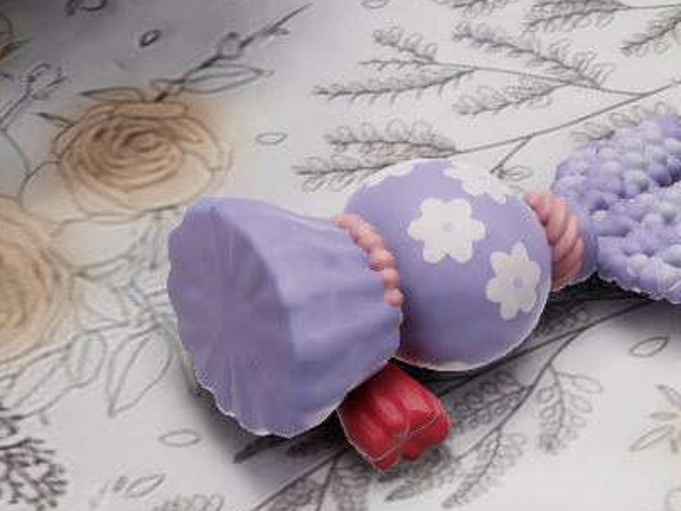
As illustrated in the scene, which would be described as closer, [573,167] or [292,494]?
[292,494]

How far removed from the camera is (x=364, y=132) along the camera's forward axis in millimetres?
523

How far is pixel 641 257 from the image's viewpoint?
1.592ft

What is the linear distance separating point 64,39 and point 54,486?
98 mm

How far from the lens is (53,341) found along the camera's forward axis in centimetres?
48.6

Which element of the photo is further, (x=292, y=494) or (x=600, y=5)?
(x=600, y=5)

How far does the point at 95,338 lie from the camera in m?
0.49

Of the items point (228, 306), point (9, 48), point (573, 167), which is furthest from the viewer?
point (9, 48)

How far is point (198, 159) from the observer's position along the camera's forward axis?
0.52 metres

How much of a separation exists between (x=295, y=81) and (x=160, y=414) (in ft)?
0.25

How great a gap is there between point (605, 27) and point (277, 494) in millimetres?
117

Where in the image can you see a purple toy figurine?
[479, 250]

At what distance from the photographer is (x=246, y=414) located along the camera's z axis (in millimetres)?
462

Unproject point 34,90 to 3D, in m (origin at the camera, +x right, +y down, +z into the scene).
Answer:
(-0.048, -0.026, 0.527)

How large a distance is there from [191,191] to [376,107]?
0.04 m

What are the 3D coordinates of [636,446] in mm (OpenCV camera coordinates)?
(42, 27, 475)

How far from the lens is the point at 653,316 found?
49.5 cm

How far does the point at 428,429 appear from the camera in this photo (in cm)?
46.9
